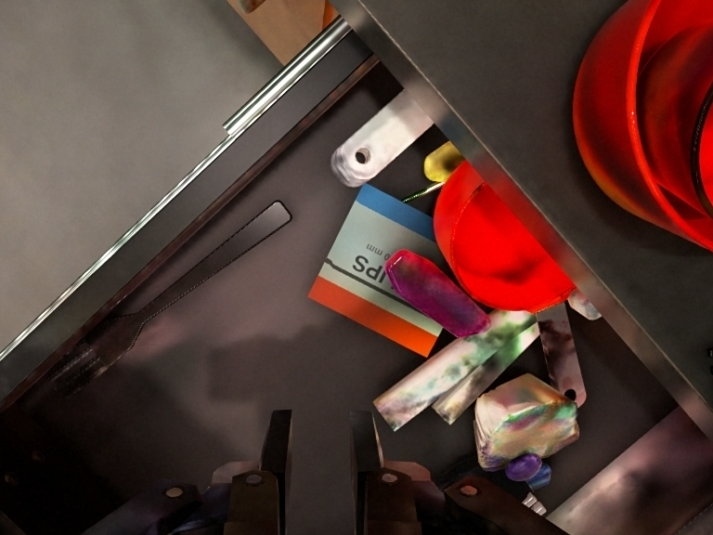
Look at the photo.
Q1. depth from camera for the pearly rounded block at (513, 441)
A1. roughly 34.6cm

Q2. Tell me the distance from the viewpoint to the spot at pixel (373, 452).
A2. roughly 18.1cm

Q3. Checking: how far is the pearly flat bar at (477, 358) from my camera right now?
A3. roughly 35.4cm

